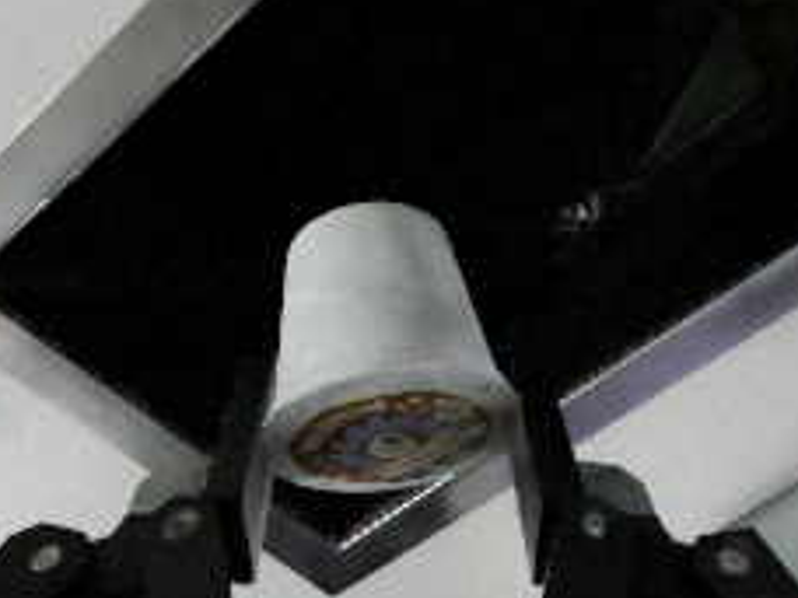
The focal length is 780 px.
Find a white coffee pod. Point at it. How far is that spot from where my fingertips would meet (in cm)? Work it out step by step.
Where the fingertips would meet: at (392, 387), depth ≈ 16.5 cm
White coffee pod: at (372, 274), depth ≈ 14.8 cm
Forward = object depth − fingertip depth = 14.8 − 16.5 = -1.7 cm
Right of the fingertips ≈ -0.4 cm
Down from the fingertips ≈ -2.5 cm
Straight-line distance = √(forward² + right² + down²) = √((-1.7)² + (-0.4)² + (-2.5)²) = 3.0 cm
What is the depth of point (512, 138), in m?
0.432
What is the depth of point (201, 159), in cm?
53.0
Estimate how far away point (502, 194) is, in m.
0.413
